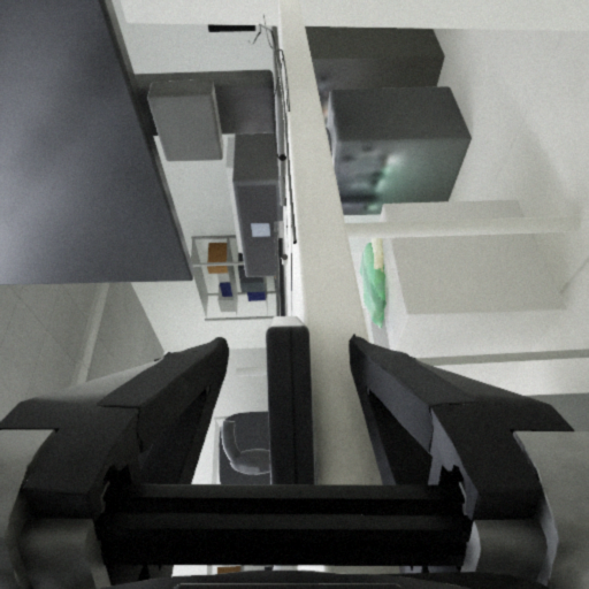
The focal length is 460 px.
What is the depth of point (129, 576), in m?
0.093
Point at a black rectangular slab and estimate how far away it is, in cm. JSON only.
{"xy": [295, 414], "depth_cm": 14.4}
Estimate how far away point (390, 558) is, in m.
0.081
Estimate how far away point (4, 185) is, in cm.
56.6
